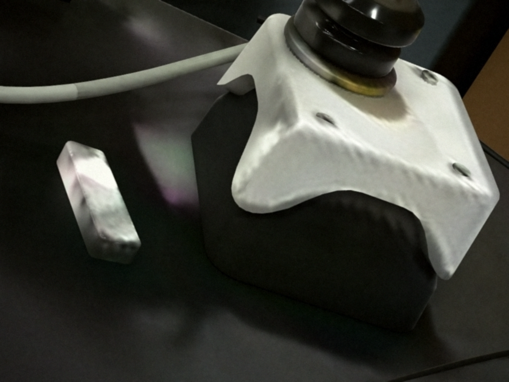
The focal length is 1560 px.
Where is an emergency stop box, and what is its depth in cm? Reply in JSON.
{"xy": [331, 130], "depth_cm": 45.7}
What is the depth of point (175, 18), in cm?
59.3
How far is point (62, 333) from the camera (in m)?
0.418
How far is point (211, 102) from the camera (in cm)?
55.5
